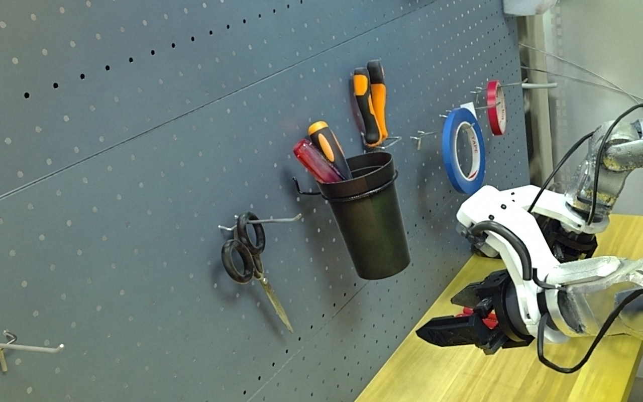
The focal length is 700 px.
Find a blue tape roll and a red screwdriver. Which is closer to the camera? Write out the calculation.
Blue tape roll: pixel (475, 178), depth ≈ 97.8 cm
Red screwdriver: pixel (302, 148), depth ≈ 70.2 cm
Compare the depths: 70.2 < 97.8
Answer: red screwdriver
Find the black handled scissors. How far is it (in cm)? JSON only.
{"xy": [241, 246], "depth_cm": 65.2}
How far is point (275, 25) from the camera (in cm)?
72.3
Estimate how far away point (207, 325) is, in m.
0.66
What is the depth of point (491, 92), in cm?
111.9
